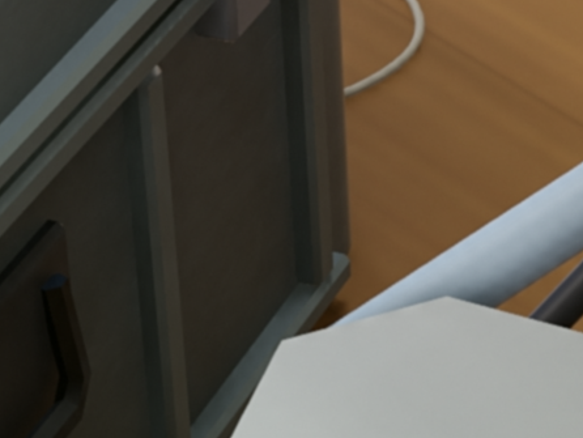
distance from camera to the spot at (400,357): 0.79 m
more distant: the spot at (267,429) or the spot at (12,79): The spot at (12,79)
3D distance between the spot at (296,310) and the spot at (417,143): 0.19 m
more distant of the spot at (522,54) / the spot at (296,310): The spot at (522,54)
